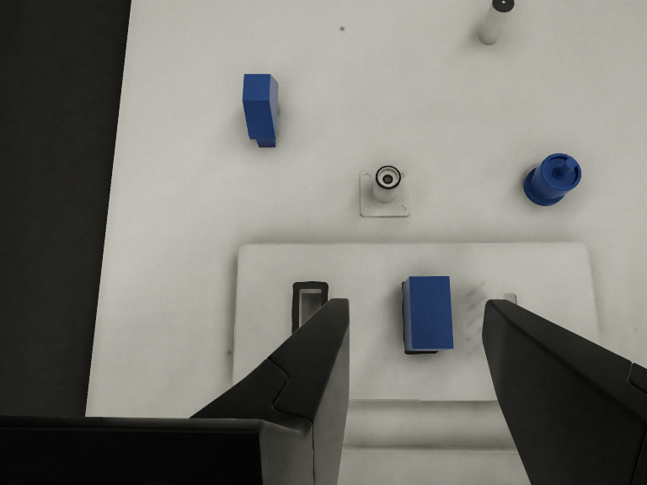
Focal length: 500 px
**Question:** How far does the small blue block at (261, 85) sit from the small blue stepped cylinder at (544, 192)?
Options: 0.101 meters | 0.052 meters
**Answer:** 0.101 meters

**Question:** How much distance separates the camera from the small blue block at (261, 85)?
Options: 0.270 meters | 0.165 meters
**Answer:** 0.165 meters

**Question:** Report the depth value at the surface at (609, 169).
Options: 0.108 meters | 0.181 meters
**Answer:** 0.181 meters

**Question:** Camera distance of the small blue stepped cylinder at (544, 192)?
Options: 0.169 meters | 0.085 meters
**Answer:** 0.169 meters

